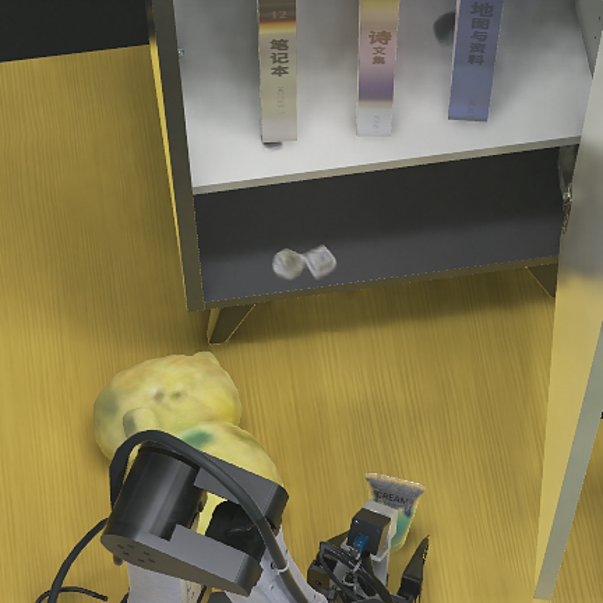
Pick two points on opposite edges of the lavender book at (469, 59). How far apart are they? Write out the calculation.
Actual size ~ 3.6 cm
Edge pixels: (452, 58), (495, 61)
Size in the image = sqrt((495 - 452)**2 + (61 - 58)**2) = 43 px
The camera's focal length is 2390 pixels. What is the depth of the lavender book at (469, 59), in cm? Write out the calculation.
Depth = focal length * actual size / size in the image = 2390 * 3.6 / 43 = 200.1 cm
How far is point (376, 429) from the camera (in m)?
2.345
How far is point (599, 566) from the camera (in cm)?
226.2
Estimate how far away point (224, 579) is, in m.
1.862
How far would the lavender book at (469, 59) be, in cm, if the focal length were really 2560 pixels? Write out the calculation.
Depth = focal length * actual size / size in the image = 2560 * 3.6 / 43 = 214.3 cm
